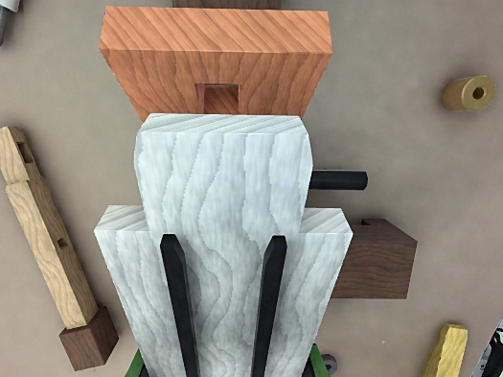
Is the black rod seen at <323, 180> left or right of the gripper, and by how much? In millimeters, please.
Right by 72mm
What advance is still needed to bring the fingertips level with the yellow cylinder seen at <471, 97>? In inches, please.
2.7in
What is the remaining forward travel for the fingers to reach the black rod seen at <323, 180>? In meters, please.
0.063m
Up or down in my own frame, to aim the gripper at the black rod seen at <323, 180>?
Up
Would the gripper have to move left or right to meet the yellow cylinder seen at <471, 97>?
Right
